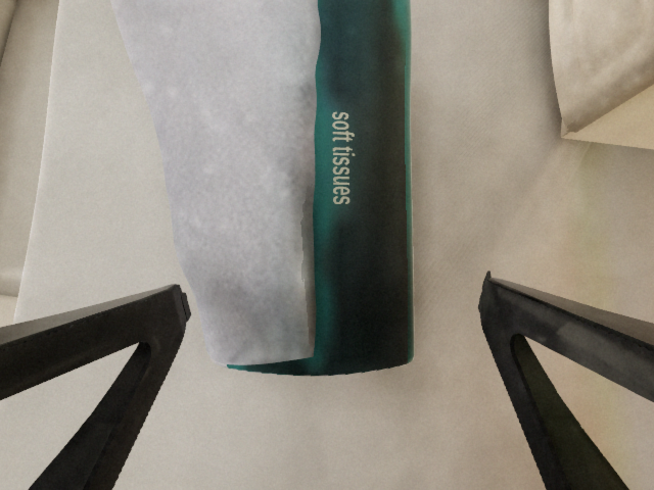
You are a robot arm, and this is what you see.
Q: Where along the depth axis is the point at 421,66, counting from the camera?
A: Approx. 180 mm.
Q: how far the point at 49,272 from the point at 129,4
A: Approx. 155 mm.
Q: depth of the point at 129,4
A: Approx. 108 mm.
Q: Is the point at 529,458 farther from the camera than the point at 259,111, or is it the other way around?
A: The point at 529,458.
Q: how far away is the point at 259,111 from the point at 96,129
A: Approx. 148 mm.
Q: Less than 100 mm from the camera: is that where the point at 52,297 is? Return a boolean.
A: False
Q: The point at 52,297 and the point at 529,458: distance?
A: Approx. 279 mm.
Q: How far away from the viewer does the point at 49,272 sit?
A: Approx. 187 mm.
